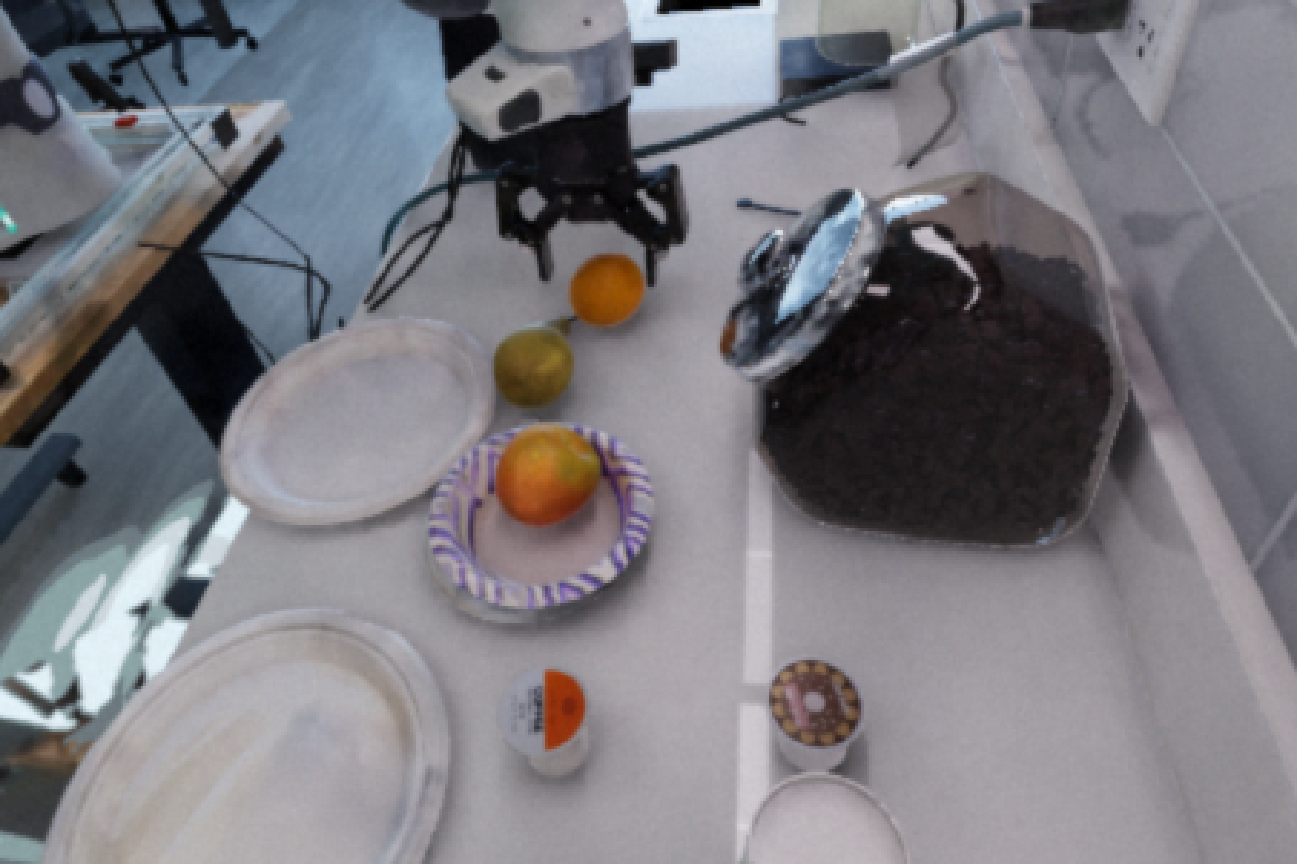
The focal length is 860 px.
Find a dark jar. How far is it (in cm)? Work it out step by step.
Position in the image: (928, 429)
Edges: (863, 530), (1072, 219)
Size in the image = √((1072 - 863)² + (530 - 219)²) = 375 px
Real size ≈ 21.8 cm
Depth = focal length · real size / size in the image = 860 · 21.8 / 375 = 50.0 cm
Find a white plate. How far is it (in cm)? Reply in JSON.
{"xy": [302, 779], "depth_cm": 49.1}
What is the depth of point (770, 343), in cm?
47.7
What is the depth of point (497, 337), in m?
0.756
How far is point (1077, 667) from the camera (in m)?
0.474
